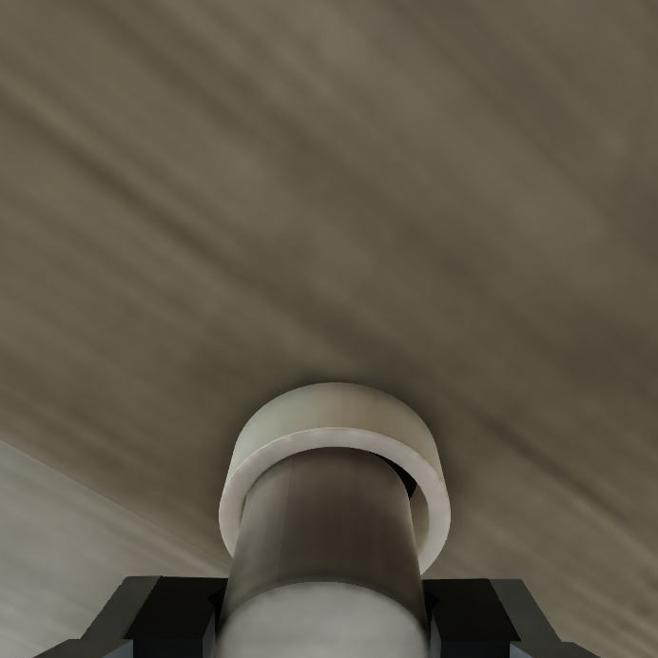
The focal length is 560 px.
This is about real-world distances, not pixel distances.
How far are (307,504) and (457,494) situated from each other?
1.69 inches

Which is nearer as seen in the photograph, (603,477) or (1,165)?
(1,165)

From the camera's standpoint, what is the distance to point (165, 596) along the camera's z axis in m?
0.076

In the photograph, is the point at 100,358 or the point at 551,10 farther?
the point at 100,358

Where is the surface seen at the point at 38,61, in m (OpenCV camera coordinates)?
(-0.041, -0.038, 0.080)

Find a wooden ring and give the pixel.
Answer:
(340, 407)

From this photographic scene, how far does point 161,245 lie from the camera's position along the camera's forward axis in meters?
0.091

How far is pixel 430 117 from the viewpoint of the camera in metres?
0.082

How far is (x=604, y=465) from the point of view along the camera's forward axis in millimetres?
109

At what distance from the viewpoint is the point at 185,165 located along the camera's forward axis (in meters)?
0.086

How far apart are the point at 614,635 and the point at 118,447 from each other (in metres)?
0.119

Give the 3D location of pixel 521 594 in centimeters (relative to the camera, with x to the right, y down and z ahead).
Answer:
(2.6, 3.6, 7.6)

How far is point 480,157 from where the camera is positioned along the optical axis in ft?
0.278

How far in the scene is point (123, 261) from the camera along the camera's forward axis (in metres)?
0.093

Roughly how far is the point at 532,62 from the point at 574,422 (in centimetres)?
6.3

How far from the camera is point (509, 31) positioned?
0.254 feet
